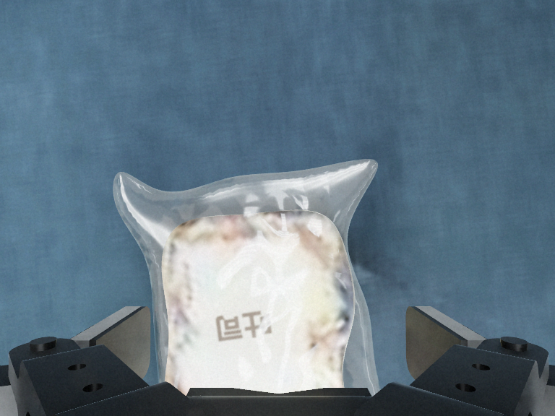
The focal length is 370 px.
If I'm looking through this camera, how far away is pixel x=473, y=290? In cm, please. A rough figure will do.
17

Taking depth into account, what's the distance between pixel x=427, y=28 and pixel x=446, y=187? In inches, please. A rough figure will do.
3

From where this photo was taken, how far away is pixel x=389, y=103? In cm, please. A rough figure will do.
17

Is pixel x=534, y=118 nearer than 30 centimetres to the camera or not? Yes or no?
Yes.

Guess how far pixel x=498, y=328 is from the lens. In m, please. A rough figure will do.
0.17

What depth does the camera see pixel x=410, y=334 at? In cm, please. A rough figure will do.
12

